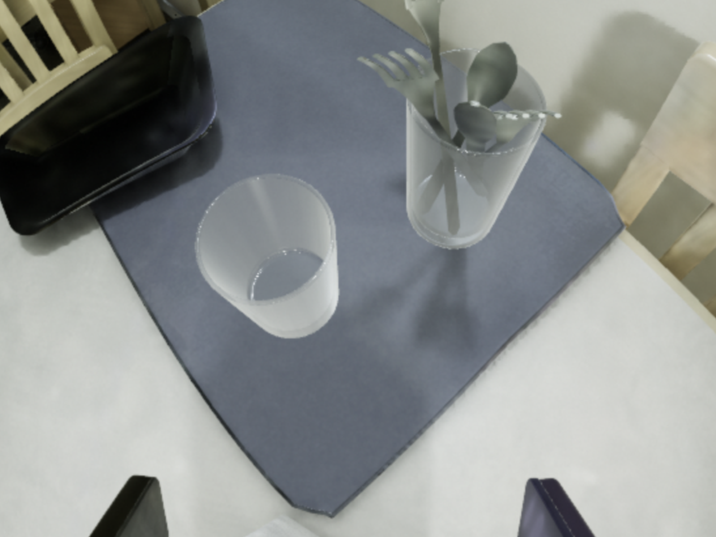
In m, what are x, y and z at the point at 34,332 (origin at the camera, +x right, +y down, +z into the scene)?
(-0.263, 0.052, 0.356)

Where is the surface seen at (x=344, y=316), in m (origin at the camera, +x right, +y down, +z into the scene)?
(-0.009, 0.033, 0.347)

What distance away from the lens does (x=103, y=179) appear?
1.296 ft

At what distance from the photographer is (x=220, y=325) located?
348 millimetres

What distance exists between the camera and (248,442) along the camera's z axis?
316mm

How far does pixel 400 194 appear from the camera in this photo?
379mm

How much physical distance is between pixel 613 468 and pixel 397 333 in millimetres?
180

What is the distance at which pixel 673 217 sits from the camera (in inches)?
20.05

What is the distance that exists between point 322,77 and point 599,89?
29.5 centimetres

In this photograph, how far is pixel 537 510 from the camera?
0.326 feet

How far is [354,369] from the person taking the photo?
33.3cm

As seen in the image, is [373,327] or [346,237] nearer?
[373,327]

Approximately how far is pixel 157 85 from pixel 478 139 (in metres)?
0.327

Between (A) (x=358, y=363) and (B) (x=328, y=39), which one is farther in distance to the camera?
(B) (x=328, y=39)

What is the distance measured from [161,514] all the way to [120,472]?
256 millimetres

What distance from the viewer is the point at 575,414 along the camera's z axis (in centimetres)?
31.8

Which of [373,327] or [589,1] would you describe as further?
[589,1]
